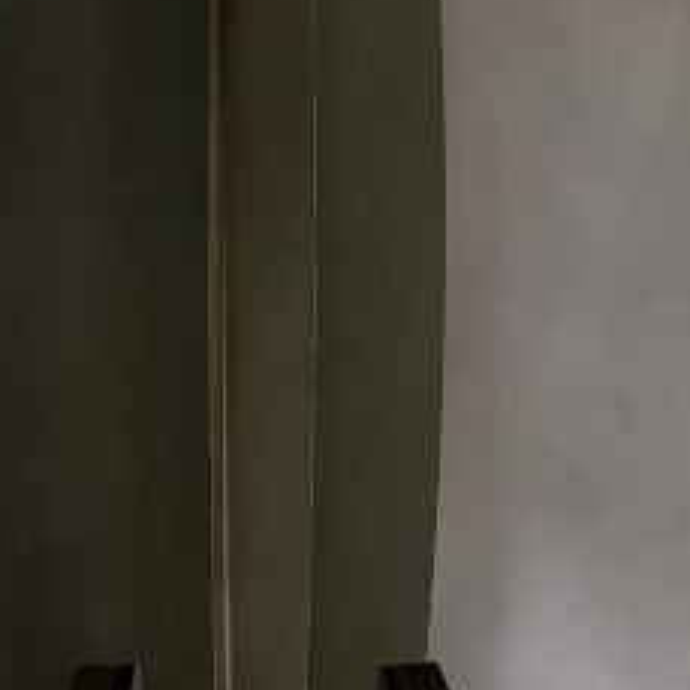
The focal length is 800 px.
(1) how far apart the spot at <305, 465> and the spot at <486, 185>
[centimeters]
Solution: 32.4
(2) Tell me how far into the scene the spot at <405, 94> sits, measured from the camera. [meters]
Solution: 0.192
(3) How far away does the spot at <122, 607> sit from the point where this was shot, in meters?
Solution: 0.146
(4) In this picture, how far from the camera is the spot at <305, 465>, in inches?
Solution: 5.2
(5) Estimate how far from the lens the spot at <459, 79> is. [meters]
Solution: 0.428
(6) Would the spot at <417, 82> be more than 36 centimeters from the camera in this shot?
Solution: no
